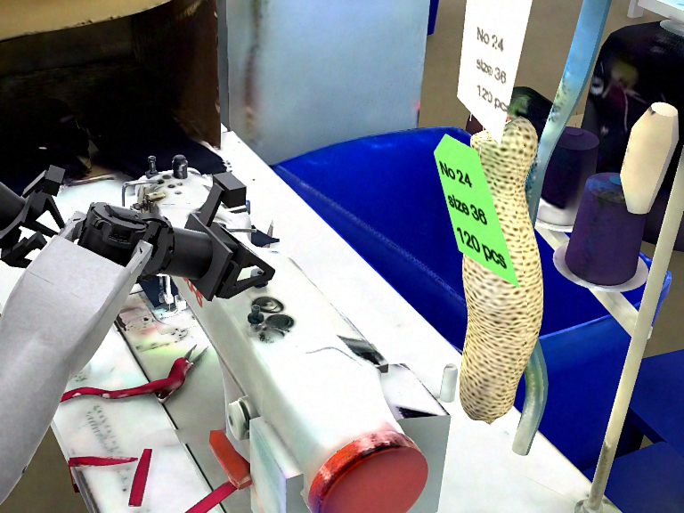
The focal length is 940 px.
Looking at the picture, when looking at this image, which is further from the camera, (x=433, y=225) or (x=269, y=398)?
(x=433, y=225)

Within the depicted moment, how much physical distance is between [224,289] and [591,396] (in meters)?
0.926

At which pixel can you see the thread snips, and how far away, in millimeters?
(177, 379), 1404 millimeters

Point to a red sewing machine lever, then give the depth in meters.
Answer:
(239, 474), 1.148 meters

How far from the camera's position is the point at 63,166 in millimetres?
1894

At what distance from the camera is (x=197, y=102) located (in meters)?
2.121

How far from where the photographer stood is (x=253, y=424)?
1.089 m

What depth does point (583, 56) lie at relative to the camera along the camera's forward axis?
0.940 metres

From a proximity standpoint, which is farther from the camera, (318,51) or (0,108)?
(318,51)

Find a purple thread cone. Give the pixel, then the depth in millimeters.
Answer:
[606, 217], 1082 millimeters

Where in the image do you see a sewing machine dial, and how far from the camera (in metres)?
(239,427), 1.125 metres

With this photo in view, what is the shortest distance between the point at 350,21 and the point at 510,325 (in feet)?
4.238

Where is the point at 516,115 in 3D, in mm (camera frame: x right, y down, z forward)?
(534, -433, 2891)

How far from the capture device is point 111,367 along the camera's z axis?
144.3 centimetres

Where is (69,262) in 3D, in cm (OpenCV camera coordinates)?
(-28.0, 0.6, 96.9)

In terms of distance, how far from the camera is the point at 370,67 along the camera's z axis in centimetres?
226.4

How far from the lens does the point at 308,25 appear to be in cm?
213.0

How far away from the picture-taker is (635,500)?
5.840 feet

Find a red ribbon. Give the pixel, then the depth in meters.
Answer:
[103,394], 1.383 meters

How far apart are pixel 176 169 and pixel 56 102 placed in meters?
0.744

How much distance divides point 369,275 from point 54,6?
793 mm

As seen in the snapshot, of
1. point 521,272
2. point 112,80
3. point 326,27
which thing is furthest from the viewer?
point 112,80
